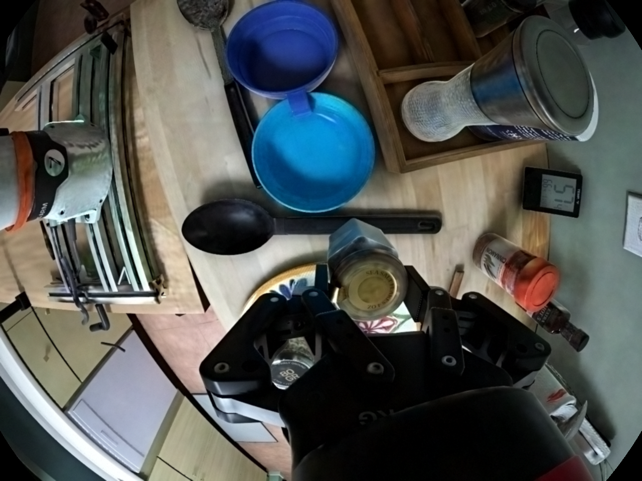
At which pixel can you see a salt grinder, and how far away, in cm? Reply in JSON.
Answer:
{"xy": [421, 108], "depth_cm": 20.0}

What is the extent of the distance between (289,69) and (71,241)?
0.521 meters

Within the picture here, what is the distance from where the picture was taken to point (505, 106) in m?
0.099

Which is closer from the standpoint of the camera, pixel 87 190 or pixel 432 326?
pixel 432 326

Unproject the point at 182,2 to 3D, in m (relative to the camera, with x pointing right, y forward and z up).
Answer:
(-0.168, 0.183, 0.289)

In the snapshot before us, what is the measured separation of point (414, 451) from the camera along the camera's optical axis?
0.030 metres

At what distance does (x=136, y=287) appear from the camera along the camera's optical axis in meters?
0.343

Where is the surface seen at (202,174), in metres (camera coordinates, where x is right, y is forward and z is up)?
(-0.138, 0.273, 0.077)

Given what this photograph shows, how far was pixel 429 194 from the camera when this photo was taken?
28.2 cm

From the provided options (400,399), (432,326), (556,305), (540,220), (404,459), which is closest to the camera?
(404,459)

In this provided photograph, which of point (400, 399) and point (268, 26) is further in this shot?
point (268, 26)

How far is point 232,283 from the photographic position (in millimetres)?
317

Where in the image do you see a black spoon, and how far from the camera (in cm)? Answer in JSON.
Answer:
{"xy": [228, 220], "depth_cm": 28.7}

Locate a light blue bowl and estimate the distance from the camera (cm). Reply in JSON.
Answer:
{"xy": [341, 162], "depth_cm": 26.7}

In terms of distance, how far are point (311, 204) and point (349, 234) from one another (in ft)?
0.285

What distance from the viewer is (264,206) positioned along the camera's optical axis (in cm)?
28.6

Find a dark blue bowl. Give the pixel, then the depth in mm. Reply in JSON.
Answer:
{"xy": [263, 51], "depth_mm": 228}

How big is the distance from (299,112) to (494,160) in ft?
0.814

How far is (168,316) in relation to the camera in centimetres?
142.3

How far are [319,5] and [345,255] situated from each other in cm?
28.7

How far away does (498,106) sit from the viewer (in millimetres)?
106
